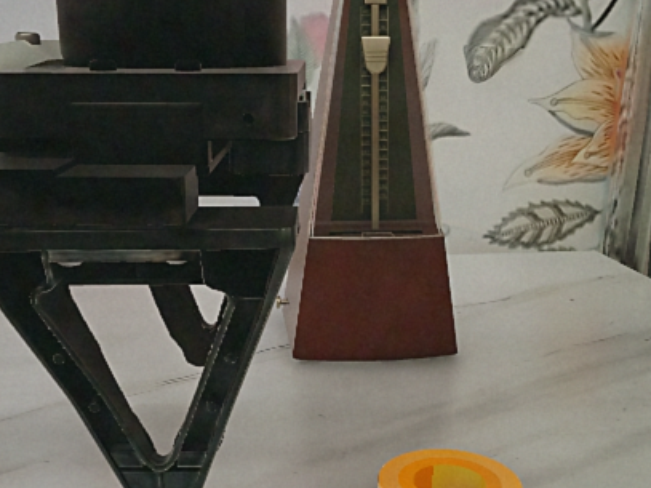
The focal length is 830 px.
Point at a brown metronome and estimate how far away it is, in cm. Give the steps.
Position in the image: (395, 311)
Edge pixels: (330, 14), (371, 361)
Span in pixels = sqrt((371 - 330)**2 + (361 - 14)**2) = 349 px
True span ~ 19.2 cm
Depth = focal length * true span / span in pixels = 830 * 19.2 / 349 = 45.7 cm
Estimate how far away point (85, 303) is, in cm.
57.1
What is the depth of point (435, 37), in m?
0.714
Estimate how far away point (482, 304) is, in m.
0.568
